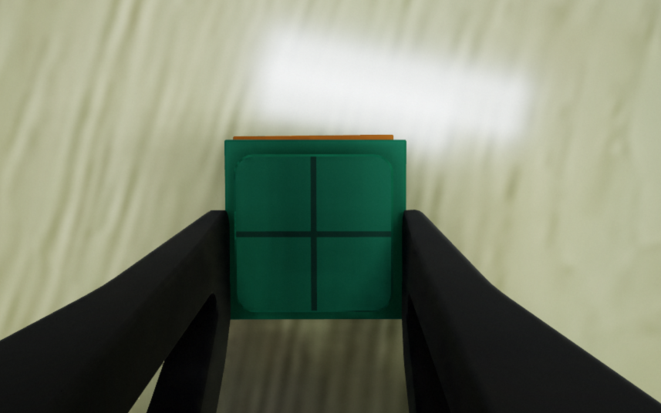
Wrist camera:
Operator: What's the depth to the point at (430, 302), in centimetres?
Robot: 7.1cm
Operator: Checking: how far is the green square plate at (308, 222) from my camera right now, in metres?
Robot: 0.099m
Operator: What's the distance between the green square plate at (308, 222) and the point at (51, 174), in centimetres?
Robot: 8.3cm
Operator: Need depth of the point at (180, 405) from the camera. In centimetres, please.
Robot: 8.8cm
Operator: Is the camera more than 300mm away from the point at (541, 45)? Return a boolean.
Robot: False
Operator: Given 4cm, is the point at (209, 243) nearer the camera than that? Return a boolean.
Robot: False
